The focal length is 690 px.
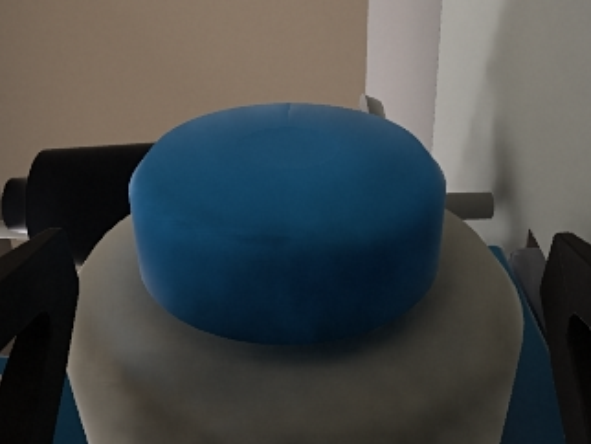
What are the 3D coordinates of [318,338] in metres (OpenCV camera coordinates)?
(0.004, 0.020, 0.116)

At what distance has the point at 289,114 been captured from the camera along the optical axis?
14.8 centimetres

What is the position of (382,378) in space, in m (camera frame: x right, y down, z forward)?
(0.014, 0.027, 0.114)

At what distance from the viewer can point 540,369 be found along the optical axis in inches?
6.96

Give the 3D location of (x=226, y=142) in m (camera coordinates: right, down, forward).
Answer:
(-0.014, -0.016, 0.134)

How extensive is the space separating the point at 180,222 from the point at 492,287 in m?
0.064

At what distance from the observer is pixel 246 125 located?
5.59 inches

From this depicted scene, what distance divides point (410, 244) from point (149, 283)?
0.159ft

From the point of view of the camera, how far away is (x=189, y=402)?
0.110 metres

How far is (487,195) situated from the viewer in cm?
28.8

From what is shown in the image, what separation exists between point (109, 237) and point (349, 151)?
6.1 centimetres

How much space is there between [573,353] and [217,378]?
5.9 cm

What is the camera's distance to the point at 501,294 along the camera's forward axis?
0.134 m

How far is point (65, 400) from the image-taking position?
17.0 cm

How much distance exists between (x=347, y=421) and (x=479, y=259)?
0.054 m

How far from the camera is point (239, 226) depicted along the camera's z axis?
0.360 feet

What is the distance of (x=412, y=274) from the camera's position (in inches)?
4.73

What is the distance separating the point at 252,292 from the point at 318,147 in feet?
0.113
